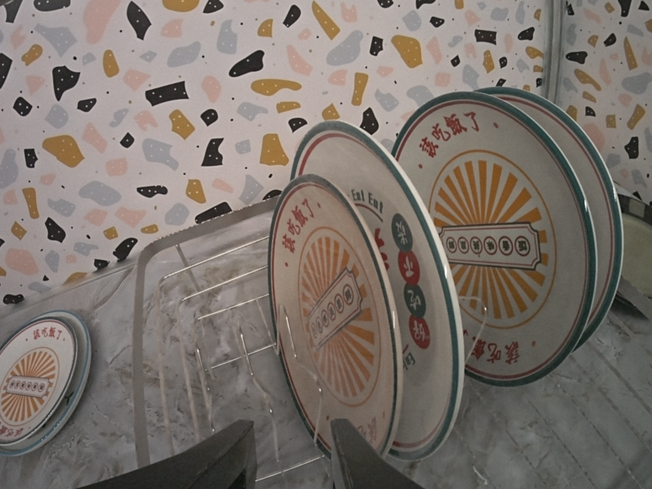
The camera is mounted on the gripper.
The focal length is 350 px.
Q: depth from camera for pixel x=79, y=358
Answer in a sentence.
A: The camera is 309mm from pixel x=79, y=358.
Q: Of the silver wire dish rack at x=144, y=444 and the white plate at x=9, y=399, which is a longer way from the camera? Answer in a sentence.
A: That's the white plate.
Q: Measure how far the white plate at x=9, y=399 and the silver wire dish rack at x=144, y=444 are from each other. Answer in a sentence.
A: The distance is about 306mm.
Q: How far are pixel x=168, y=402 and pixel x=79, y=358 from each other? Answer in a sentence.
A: That's roughly 138mm.
